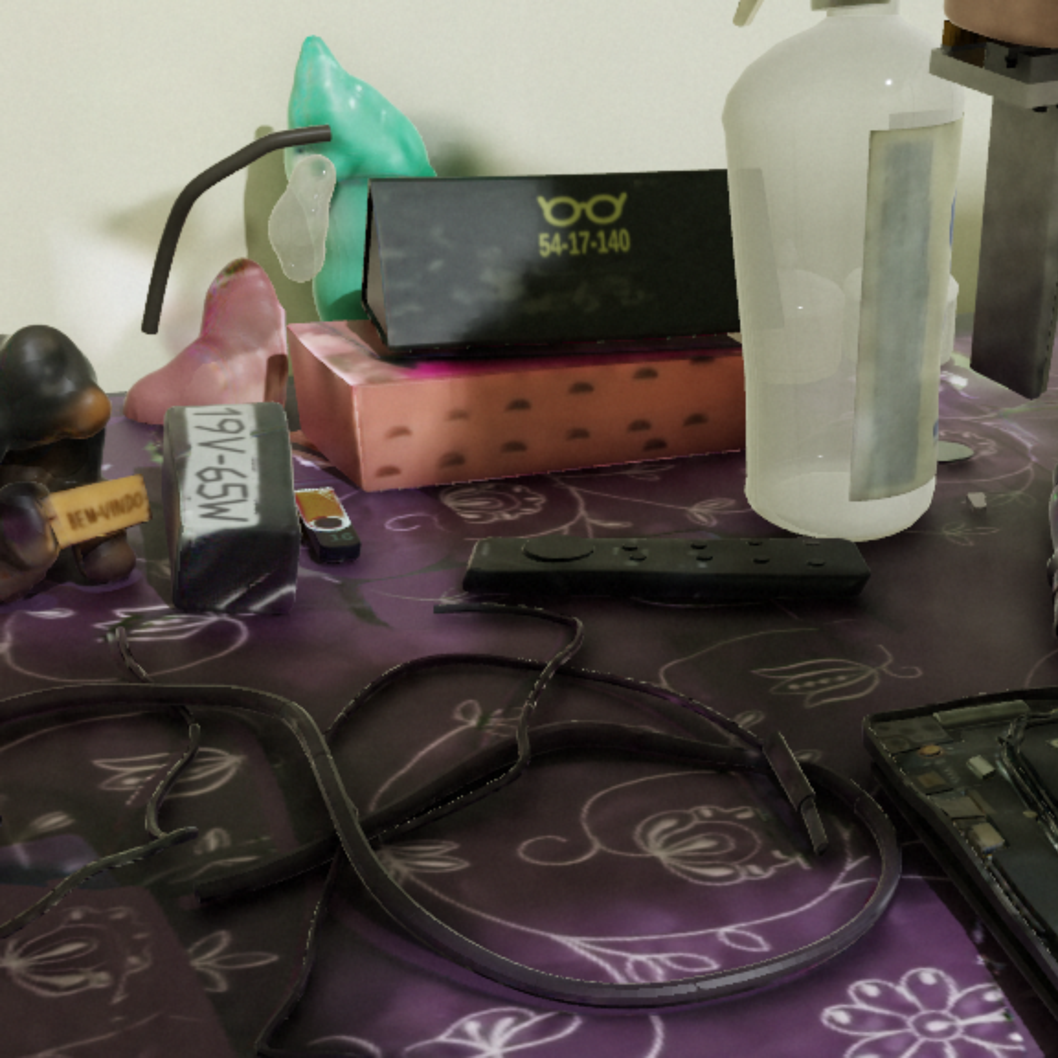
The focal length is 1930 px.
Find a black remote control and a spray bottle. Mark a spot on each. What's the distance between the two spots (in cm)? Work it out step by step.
Black remote control: at (816, 557), depth ≈ 67.4 cm
Spray bottle: at (864, 377), depth ≈ 67.9 cm
Gap in the image plane ≈ 6.5 cm
Depth gap = 67.9 − 67.4 = 0.5 cm
Total distance = √(gap in the image plane² + depth gap²) = √(6.5² + 0.5²) = 6.5 cm
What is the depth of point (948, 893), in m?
0.50
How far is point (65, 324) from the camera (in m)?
0.88
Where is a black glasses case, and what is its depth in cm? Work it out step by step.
Position in the image: (632, 254)
Edges: (547, 174), (551, 343)
Size in the image = √((551 − 547)² + (343 − 174)²) = 169 px
Real size ≈ 7.1 cm
Depth = focal length × real size / size in the image = 1930 × 7.1 / 169 = 81.1 cm
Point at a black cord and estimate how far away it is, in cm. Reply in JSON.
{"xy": [193, 695], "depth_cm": 57.7}
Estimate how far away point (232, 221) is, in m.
0.89
